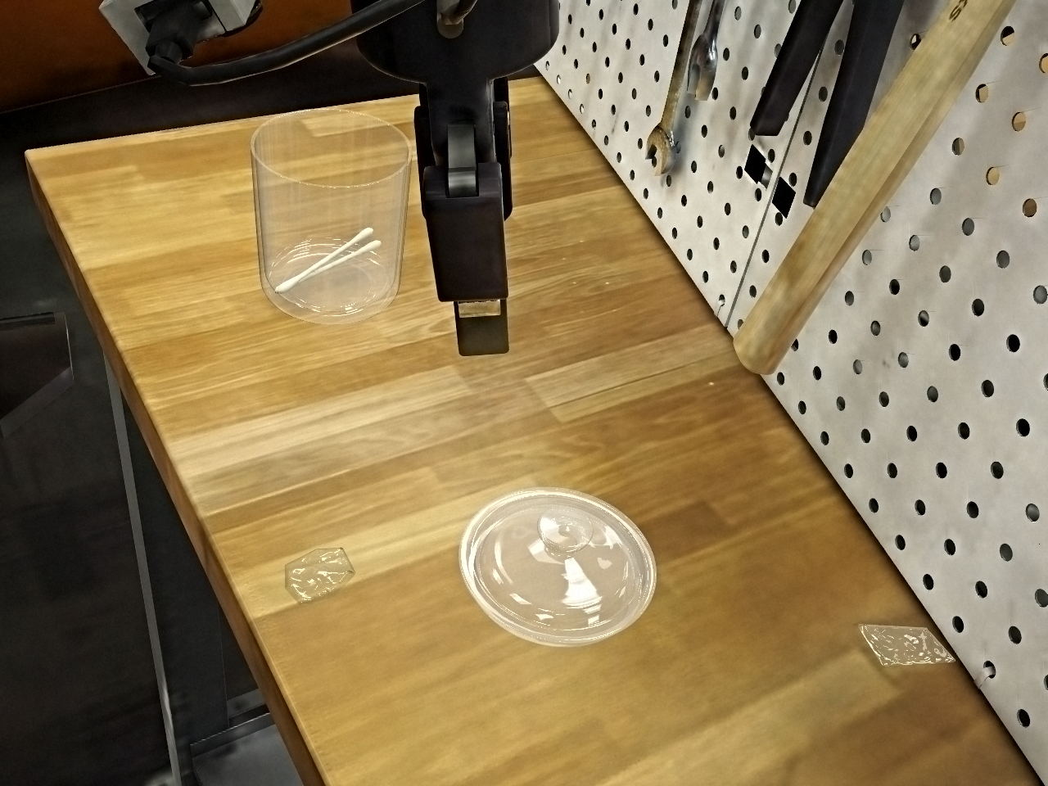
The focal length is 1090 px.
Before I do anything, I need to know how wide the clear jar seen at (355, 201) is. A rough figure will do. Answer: The clear jar seen at (355, 201) is approximately 3 in in width.
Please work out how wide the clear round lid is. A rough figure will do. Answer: The breadth of the clear round lid is about 4 in.
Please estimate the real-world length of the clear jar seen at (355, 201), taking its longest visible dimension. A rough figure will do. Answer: Measured along its longest side, the clear jar seen at (355, 201) is about 5 in.
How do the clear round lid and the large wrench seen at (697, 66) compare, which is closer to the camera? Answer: Between the clear round lid and the large wrench seen at (697, 66), the one more in the foreground is the clear round lid.
